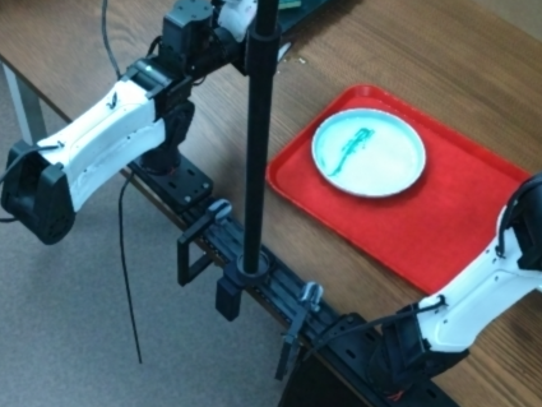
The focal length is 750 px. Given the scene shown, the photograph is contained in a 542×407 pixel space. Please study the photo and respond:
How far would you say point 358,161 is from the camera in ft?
4.336

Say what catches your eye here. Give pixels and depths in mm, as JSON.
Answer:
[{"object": "plate", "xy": [392, 149], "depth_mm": 1342}]

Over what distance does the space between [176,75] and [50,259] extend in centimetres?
105.4

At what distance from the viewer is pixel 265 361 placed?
189.3cm

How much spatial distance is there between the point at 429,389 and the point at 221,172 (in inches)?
19.26

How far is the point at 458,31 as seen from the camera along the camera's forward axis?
1.541 metres

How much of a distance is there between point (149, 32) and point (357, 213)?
1.831 feet

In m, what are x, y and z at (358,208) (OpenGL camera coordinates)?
(0.139, -0.010, -1.270)

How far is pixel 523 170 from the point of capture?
135.3 centimetres

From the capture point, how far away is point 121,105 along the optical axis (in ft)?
3.432

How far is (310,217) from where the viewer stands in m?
1.256

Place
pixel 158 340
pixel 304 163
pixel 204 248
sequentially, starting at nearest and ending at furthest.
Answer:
pixel 204 248
pixel 304 163
pixel 158 340

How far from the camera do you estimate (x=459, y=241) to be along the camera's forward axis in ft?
4.103

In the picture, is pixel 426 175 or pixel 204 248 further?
pixel 426 175

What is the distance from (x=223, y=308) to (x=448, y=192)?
42.3 cm

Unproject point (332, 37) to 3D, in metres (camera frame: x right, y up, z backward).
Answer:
(0.111, 0.316, -1.506)

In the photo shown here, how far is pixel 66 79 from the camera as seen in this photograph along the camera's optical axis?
54.65 inches
